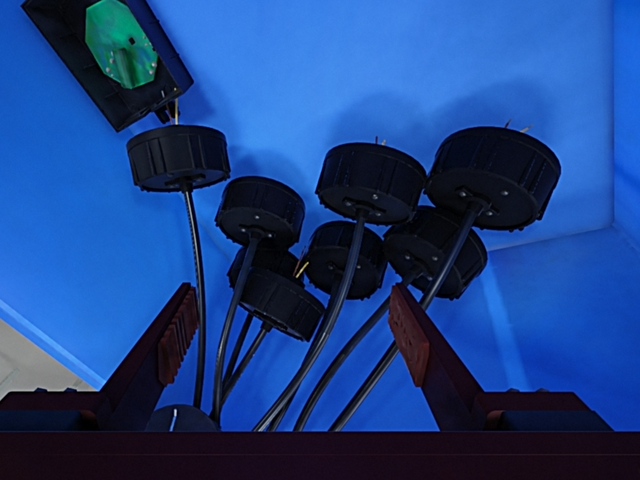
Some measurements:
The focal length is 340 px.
1. depth of the black housing at <120, 35>
Tell me briefly.
The z-distance from the camera to the black housing at <120, 35> is 228 millimetres.
2. depth of the black corded socket at <199, 153>
Tell me briefly.
The z-distance from the camera to the black corded socket at <199, 153> is 221 millimetres.
3. depth of the surface at <594, 445>
Tell me briefly.
The z-distance from the camera to the surface at <594, 445> is 75 millimetres.
4. depth of the black cord at <369, 194>
Tell me briefly.
The z-distance from the camera to the black cord at <369, 194> is 216 millimetres.
5. depth of the surface at <385, 42>
Tell me briefly.
The z-distance from the camera to the surface at <385, 42> is 213 millimetres.
